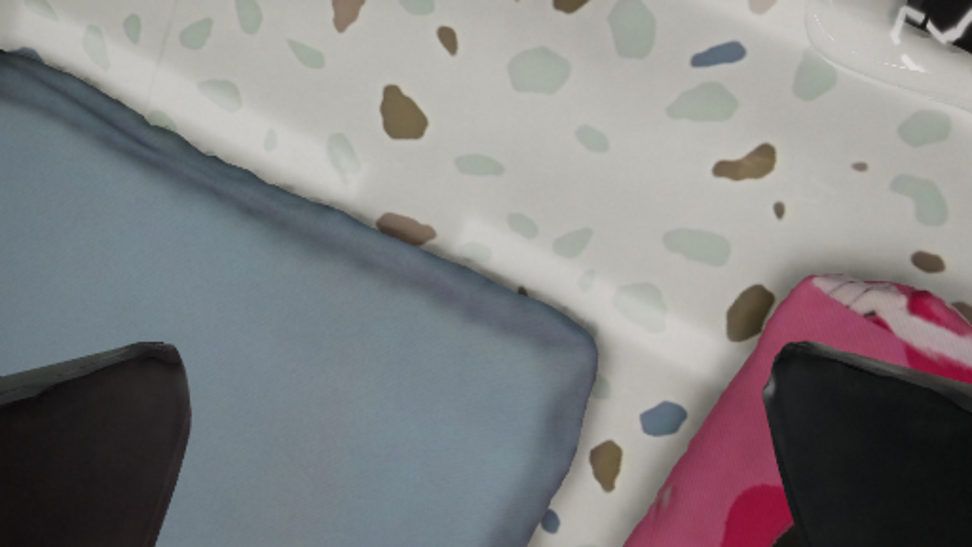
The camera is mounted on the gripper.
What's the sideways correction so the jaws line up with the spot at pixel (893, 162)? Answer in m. It comes to 0.119 metres to the right.
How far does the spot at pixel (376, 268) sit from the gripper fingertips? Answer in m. My estimate: 0.182 metres.
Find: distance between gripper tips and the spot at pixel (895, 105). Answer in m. Distance is 0.190 metres.
